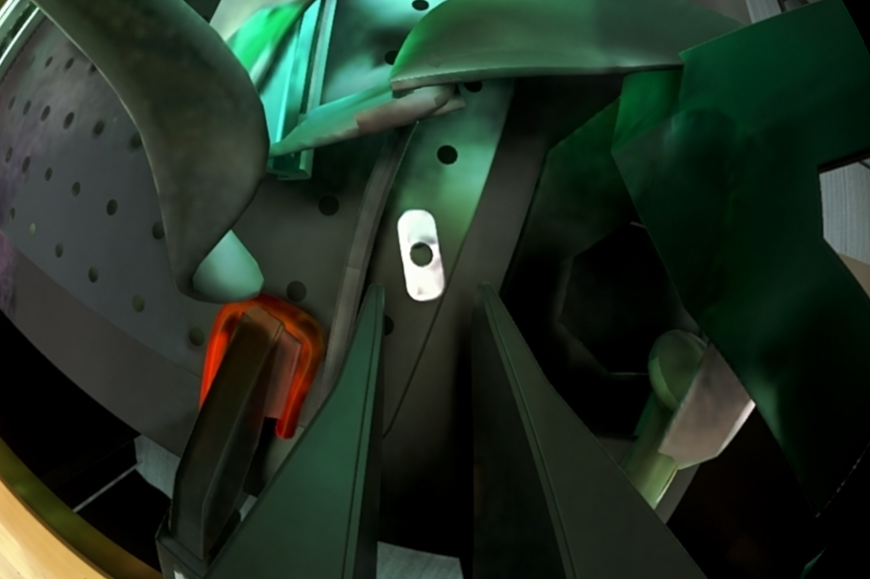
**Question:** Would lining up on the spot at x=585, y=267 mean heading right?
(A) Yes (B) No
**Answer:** A

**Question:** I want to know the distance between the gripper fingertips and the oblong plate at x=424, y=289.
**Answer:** 1.1 cm

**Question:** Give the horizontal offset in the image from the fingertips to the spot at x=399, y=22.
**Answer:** left: 0.6 cm

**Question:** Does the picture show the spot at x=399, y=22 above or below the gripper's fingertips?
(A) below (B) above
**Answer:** B

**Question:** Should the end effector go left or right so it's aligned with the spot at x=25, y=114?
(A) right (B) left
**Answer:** B

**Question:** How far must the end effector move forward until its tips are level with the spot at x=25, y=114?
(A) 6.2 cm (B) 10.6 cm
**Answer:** A

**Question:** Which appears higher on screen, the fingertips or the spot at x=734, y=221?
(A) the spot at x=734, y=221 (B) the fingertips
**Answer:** A

